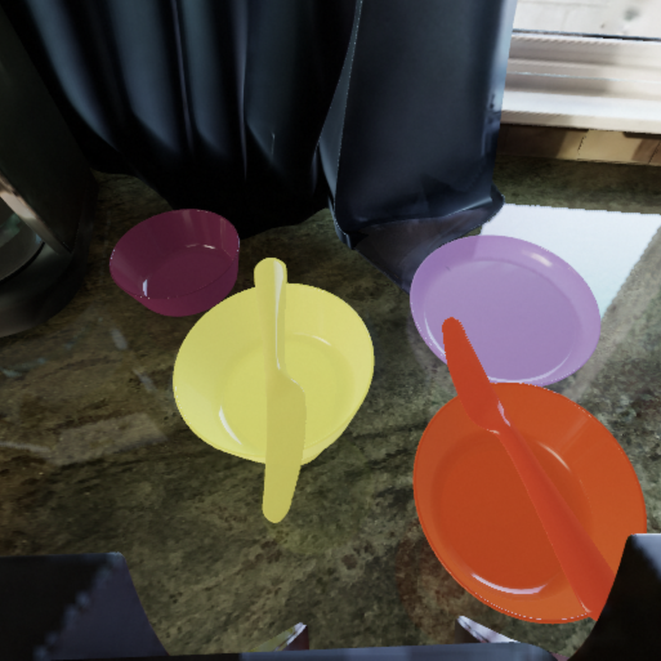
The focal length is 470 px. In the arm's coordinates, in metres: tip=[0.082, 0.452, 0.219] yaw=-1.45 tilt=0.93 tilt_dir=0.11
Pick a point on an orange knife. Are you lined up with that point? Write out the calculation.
Orange knife: pixel (589, 583)
Where the gripper would land, going straight down: (377, 656)
Error right in the picture ≈ 0.095 m
Error up in the picture ≈ 0.020 m
Picture right, in the arm's axes = (cos(yaw), sin(yaw)) = (cos(-1.45), sin(-1.45)) = (0.121, -0.993)
Picture up, in the arm's axes = (-sin(yaw), cos(yaw)) = (0.993, 0.121)
Move = error right × picture right + error up × picture up = 0.095 × (0.121, -0.993) + 0.020 × (0.993, 0.121) = (0.031, -0.092) m
Goal = tip + move = (0.082, 0.452) + (0.031, -0.092) = (0.113, 0.360) m
Distance to move = √(0.031² + (-0.092)²) = 0.097 m
Lined up (within 0.02 m)? 0.097 ≥ 0.02, so no
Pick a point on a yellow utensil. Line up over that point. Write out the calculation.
Yellow utensil: pixel (294, 409)
Where the gripper would land, going straight down: (377, 656)
Error right in the picture ≈ -0.046 m
Error up in the picture ≈ 0.108 m
Picture right, in the arm's axes = (cos(yaw), sin(yaw)) = (cos(-1.45), sin(-1.45)) = (0.121, -0.993)
Picture up, in the arm's axes = (-sin(yaw), cos(yaw)) = (0.993, 0.121)
Move = error right × picture right + error up × picture up = -0.046 × (0.121, -0.993) + 0.108 × (0.993, 0.121) = (0.102, 0.059) m
Goal = tip + move = (0.082, 0.452) + (0.102, 0.059) = (0.184, 0.511) m
Distance to move = √(0.102² + 0.059²) = 0.118 m
Already lined up (within 0.02 m)? 0.118 ≥ 0.02, so no
